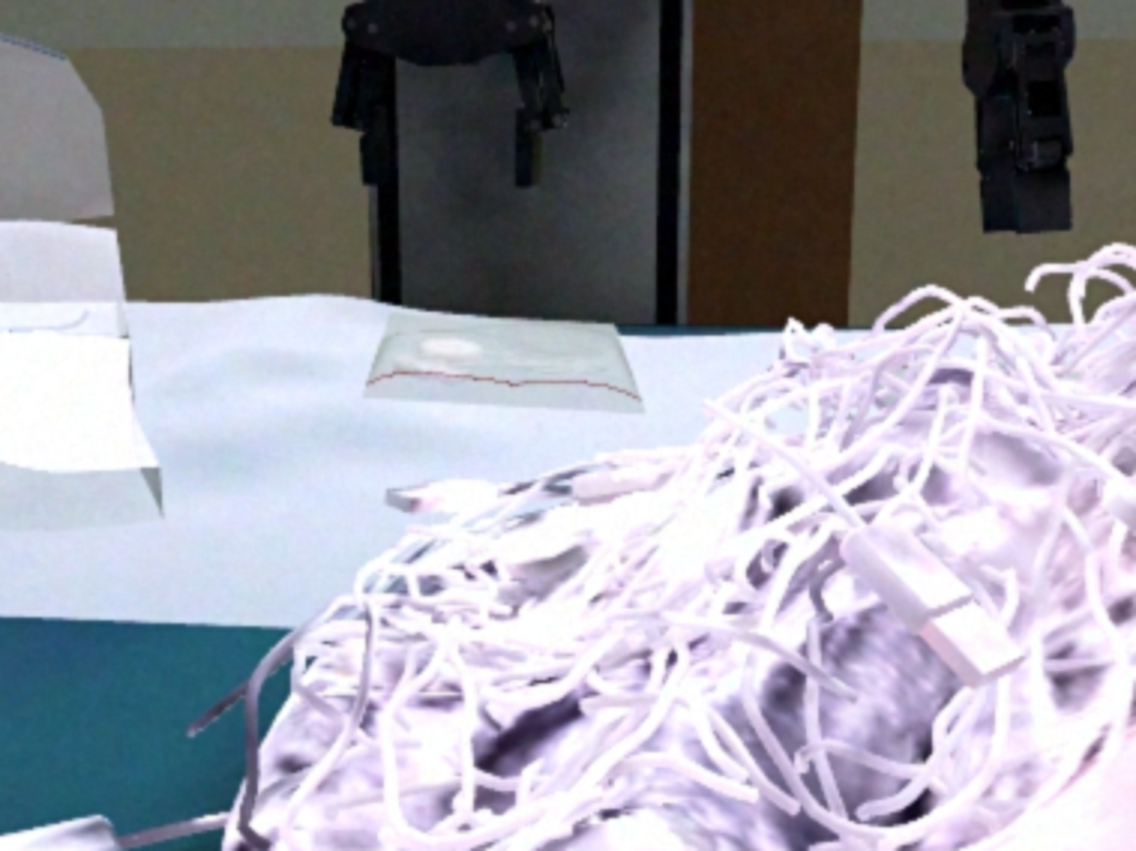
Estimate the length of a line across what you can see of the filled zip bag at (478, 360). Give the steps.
Actual size ≈ 11.0 cm
Edge pixels: (375, 355), (631, 369)
Size in the image = √((631 − 375)² + (369 − 355)²) = 256 px
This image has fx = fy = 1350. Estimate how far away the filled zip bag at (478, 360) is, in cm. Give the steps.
Distance = focal length × actual size ÷ size in the image = 1350 × 11.0 ÷ 256 = 58.0 cm
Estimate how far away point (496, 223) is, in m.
0.939
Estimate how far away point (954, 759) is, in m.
0.246
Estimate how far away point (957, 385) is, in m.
0.332
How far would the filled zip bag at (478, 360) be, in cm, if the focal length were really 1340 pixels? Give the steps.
Distance = focal length × actual size ÷ size in the image = 1340 × 11.0 ÷ 256 = 57.6 cm
